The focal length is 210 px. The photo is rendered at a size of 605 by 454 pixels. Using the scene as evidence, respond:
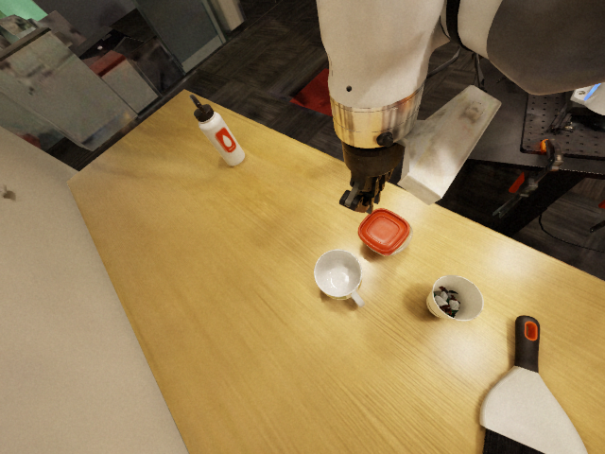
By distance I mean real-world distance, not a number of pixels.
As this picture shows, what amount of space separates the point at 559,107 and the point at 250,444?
1196mm

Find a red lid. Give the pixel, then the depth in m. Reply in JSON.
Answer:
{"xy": [393, 233], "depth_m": 0.548}

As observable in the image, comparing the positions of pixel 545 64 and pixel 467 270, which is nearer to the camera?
pixel 545 64

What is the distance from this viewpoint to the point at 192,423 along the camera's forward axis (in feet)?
1.768

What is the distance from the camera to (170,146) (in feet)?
3.805

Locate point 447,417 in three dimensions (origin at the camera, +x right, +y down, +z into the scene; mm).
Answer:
(292, 383, 432)

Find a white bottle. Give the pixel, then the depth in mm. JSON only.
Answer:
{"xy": [220, 140], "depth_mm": 833}

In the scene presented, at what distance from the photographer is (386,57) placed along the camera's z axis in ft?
0.497

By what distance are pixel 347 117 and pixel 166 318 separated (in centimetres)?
79.1

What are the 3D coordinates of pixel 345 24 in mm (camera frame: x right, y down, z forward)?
(28, -133, 141)

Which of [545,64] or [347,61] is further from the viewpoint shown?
[347,61]

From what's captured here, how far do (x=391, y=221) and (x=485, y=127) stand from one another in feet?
1.207

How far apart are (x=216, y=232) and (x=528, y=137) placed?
3.294 ft

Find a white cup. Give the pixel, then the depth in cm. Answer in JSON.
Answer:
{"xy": [472, 310], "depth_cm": 43.8}

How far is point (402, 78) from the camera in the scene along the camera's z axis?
0.551ft

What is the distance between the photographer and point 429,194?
19.5cm

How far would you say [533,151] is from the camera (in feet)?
1.885

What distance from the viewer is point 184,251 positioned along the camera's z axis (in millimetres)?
800

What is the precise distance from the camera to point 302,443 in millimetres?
470

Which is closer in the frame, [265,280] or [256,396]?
[256,396]
